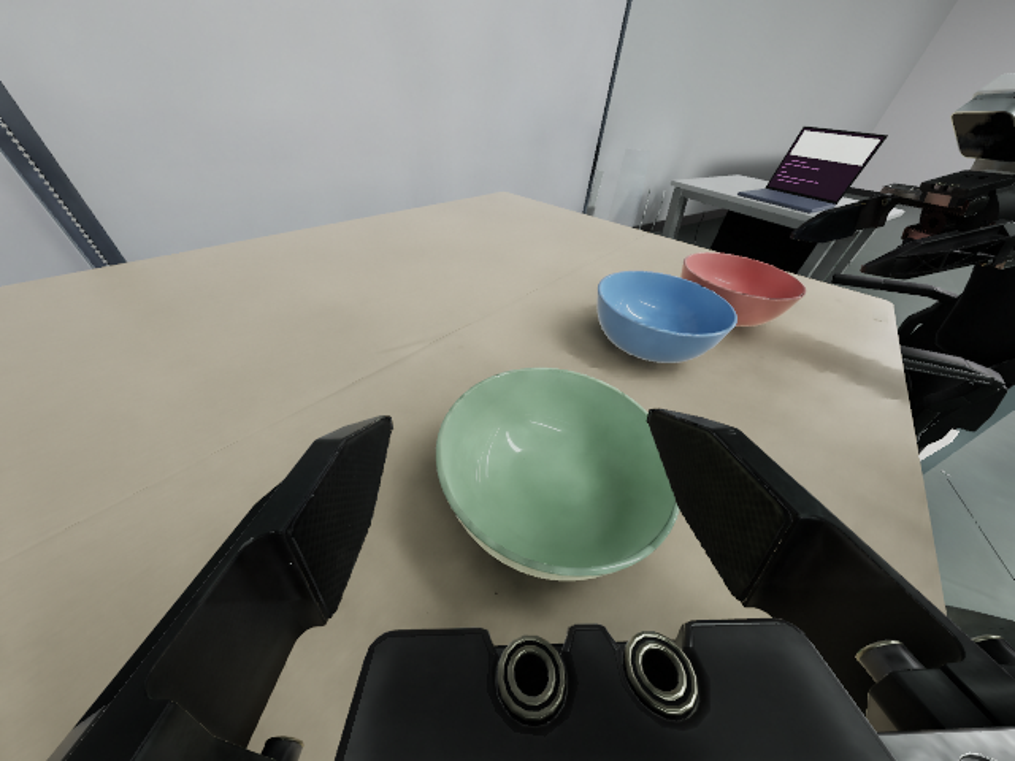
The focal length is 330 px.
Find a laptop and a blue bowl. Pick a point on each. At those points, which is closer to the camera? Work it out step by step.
Laptop: pixel (833, 170), depth ≈ 125.0 cm
Blue bowl: pixel (685, 324), depth ≈ 37.0 cm
Comparison: 37.0 < 125.0
Closer: blue bowl
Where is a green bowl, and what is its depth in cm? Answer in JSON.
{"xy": [563, 455], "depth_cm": 23.8}
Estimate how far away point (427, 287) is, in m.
0.432
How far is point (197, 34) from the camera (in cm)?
46.9
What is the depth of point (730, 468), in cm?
7.0
